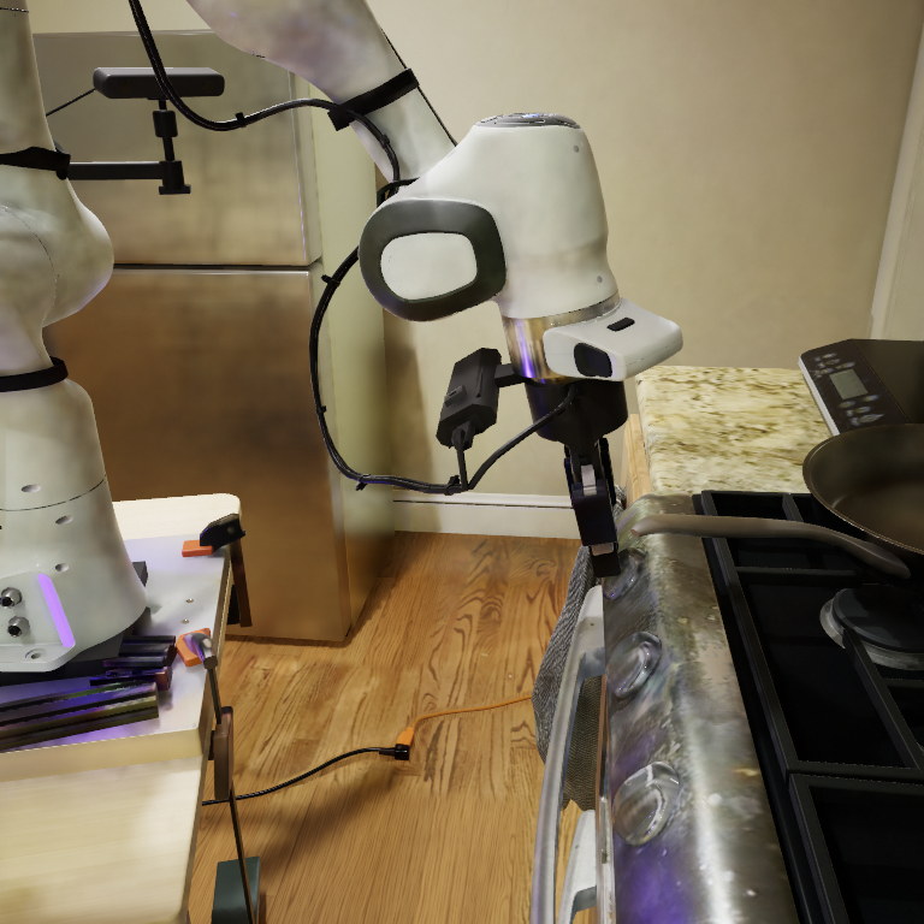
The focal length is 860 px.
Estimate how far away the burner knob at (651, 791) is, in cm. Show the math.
Physical span ≈ 5.1 cm
Endpoints: (618, 836), (671, 766)
Span in pixels = √((671 - 618)² + (836 - 766)²) = 88 px
Distance = focal length × physical span / span in pixels = 860 × 5.1 / 88 = 49.8 cm
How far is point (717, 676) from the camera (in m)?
0.560
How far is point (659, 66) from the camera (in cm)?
218.0
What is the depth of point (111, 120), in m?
1.697
